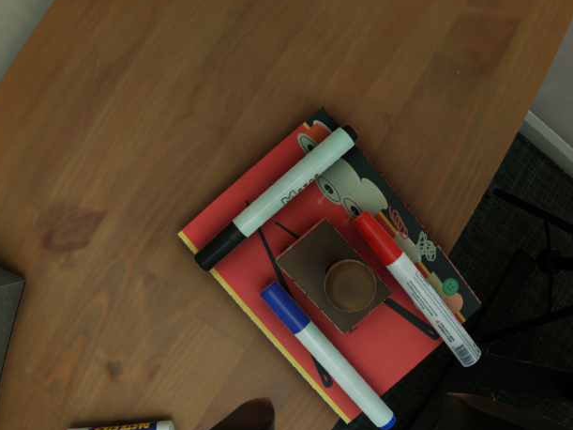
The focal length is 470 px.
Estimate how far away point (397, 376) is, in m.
0.319
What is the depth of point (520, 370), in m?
1.052
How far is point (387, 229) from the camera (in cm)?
30.8
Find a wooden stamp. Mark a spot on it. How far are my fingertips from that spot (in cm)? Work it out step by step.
Where the fingertips would meet: at (364, 416), depth ≈ 14.8 cm
Wooden stamp: at (326, 284), depth ≈ 23.7 cm
Forward = object depth − fingertip depth = 23.7 − 14.8 = 8.9 cm
Right of the fingertips ≈ -0.3 cm
Down from the fingertips ≈ -4.0 cm
Total distance = √(forward² + right² + down²) = √(8.9² + (-0.3)² + (-4.0)²) = 9.8 cm
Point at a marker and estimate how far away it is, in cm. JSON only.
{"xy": [412, 277], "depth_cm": 29.5}
